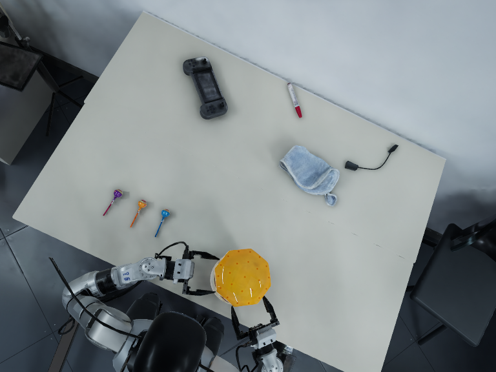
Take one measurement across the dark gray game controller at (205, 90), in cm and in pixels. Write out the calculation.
Actual size: about 22.0 cm
Edges: (193, 58), (216, 116)
Size in pixels = sqrt((216 - 193)^2 + (116 - 58)^2) = 62 px
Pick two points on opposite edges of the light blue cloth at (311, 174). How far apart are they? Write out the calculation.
Actual size: about 20.0 cm
Edges: (284, 156), (332, 188)
Size in pixels = sqrt((332 - 284)^2 + (188 - 156)^2) = 58 px
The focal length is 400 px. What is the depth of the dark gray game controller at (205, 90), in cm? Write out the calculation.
Distance = focal length * actual size / size in pixels = 400 * 22.0 / 62 = 141.9 cm
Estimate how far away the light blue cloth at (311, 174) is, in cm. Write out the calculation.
Distance = focal length * actual size / size in pixels = 400 * 20.0 / 58 = 137.9 cm
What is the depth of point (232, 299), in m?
1.025
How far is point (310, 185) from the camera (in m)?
1.332
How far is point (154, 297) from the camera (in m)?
1.441
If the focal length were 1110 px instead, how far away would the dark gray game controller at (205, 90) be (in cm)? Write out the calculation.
Distance = focal length * actual size / size in pixels = 1110 * 22.0 / 62 = 393.9 cm
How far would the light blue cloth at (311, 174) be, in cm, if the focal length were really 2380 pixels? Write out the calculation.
Distance = focal length * actual size / size in pixels = 2380 * 20.0 / 58 = 820.7 cm
